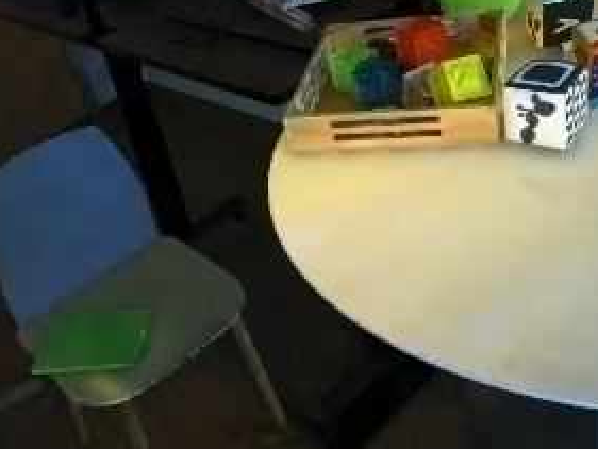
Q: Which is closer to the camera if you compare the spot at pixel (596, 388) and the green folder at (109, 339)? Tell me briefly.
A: The spot at pixel (596, 388) is nearer.
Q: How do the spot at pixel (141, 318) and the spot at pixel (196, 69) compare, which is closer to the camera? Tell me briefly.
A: Pretty sure it's the spot at pixel (196, 69).
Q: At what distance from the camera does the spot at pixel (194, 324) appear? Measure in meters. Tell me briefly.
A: Roughly 1.89m from the viewpoint.
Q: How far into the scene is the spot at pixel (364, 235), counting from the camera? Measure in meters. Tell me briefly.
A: The depth is 0.99m.
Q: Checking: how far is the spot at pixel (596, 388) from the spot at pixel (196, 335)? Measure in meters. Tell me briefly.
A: Best guess: 1.21m.
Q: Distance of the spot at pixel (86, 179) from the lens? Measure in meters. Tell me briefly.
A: Around 2.02m.
